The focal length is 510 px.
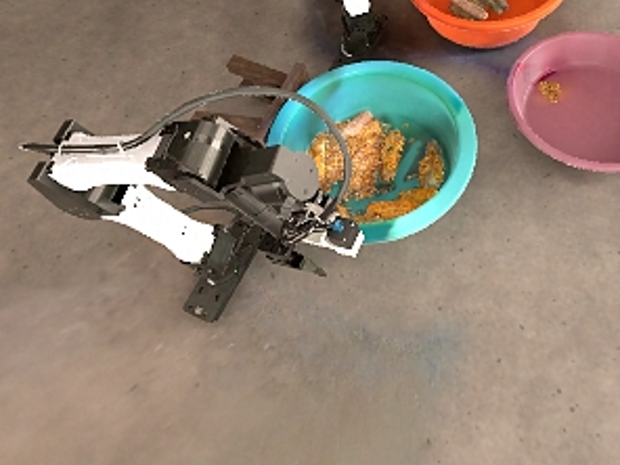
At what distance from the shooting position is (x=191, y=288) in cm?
111.6

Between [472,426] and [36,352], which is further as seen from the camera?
[36,352]

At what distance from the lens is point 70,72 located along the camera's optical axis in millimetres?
1454

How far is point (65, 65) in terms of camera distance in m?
1.468

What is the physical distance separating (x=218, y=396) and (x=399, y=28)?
93.8cm

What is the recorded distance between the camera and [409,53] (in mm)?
1216

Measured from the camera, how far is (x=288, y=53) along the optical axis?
1307mm

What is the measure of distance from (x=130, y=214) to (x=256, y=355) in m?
0.375

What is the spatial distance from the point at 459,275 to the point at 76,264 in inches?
31.72

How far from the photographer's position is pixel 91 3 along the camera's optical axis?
1.564m

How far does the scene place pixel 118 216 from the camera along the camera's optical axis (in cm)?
80.0

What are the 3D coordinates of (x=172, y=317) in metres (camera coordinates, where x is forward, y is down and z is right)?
(1.102, 0.145, -0.253)

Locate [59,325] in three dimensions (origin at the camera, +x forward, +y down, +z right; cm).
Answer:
(115.6, 15.9, -47.9)

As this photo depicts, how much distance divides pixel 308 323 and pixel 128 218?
0.393 metres

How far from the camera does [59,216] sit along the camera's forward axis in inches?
49.73
